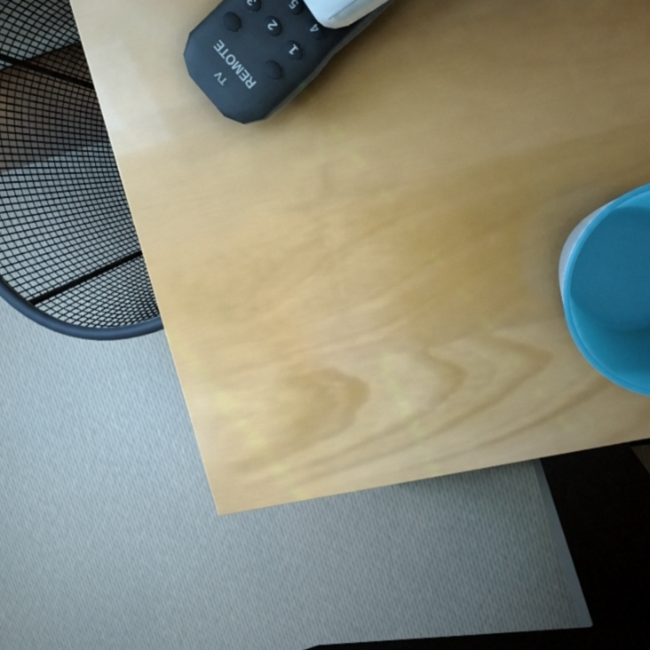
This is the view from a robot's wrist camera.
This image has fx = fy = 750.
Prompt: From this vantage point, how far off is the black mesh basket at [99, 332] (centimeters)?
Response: Approximately 75.0 cm

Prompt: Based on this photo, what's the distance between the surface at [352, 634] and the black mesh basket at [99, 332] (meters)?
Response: Approximately 0.770 m

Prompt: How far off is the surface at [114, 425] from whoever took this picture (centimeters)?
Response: Approximately 125.4 cm

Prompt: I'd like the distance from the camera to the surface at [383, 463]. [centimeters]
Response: Approximately 37.6 cm

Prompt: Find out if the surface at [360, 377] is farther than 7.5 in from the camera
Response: Yes

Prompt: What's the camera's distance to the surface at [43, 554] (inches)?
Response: Approximately 52.3 in

